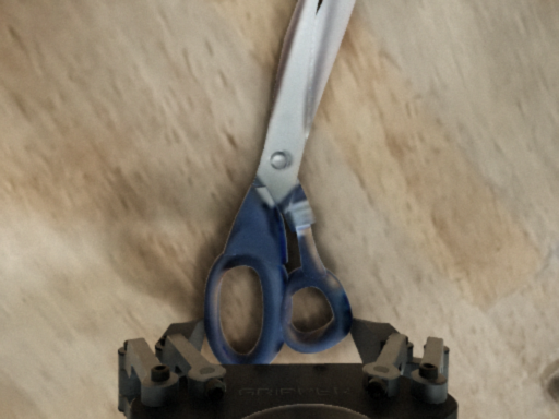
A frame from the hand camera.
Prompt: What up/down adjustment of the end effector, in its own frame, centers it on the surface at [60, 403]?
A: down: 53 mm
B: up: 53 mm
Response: A

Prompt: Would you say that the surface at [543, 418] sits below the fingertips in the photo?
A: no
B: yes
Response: B

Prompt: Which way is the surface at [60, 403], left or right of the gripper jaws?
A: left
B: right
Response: A

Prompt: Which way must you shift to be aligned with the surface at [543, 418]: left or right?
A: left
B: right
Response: B

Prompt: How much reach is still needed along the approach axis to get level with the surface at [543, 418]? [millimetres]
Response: 14 mm.

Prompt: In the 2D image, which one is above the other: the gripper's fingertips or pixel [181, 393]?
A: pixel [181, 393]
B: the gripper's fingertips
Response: B

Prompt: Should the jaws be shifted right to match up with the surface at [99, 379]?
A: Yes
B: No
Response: B

